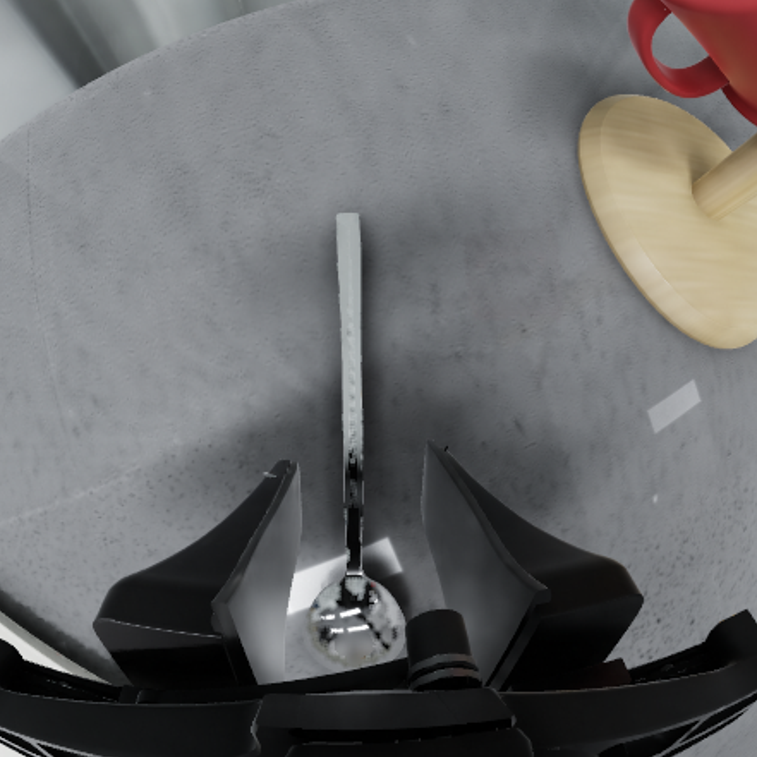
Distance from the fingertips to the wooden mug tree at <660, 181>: 0.198m.
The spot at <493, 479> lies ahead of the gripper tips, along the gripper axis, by 0.023m.
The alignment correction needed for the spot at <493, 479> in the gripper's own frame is 0.051m right and 0.019m down.
